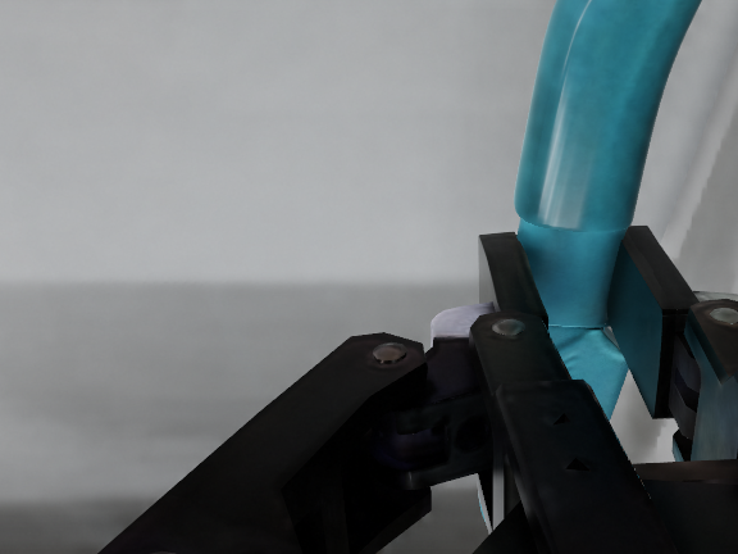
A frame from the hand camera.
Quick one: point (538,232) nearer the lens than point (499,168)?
yes
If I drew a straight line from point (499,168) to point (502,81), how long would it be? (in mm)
27
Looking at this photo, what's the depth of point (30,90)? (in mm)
209
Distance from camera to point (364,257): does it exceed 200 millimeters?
yes
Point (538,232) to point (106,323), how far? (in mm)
160
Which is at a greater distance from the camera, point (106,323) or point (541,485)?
point (106,323)
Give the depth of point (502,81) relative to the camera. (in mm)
214
